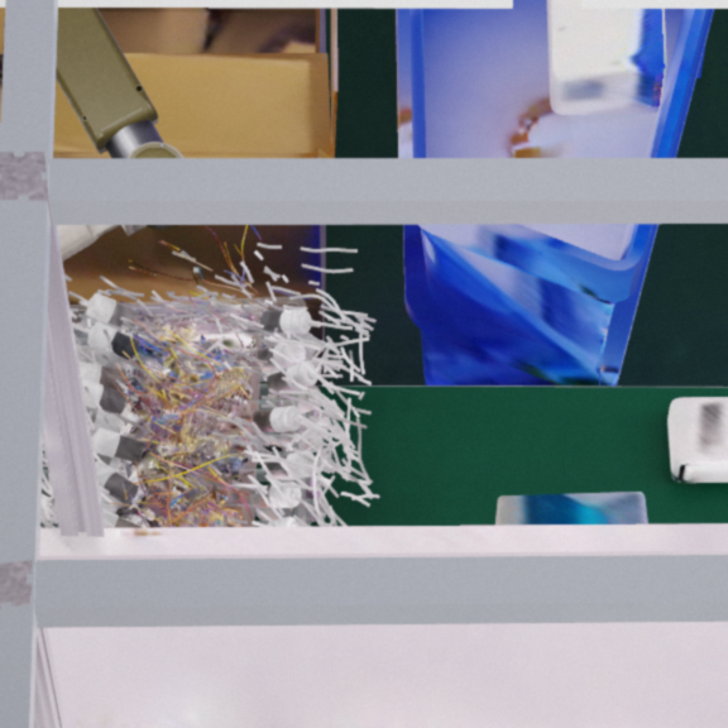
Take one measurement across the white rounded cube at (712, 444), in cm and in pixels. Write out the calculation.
Real size ≈ 9.5 cm
Edge pixels: (712, 396), (712, 482)
Size in the image = 482 − 396 = 86 px
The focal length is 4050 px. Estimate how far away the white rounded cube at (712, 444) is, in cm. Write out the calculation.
Depth = focal length × real size / size in the image = 4050 × 9.5 / 86 = 447.4 cm
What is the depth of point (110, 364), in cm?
437.4
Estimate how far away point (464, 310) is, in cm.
497.3
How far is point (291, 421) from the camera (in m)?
4.330
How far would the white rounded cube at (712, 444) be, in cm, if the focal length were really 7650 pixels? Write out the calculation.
Depth = focal length × real size / size in the image = 7650 × 9.5 / 86 = 845.1 cm
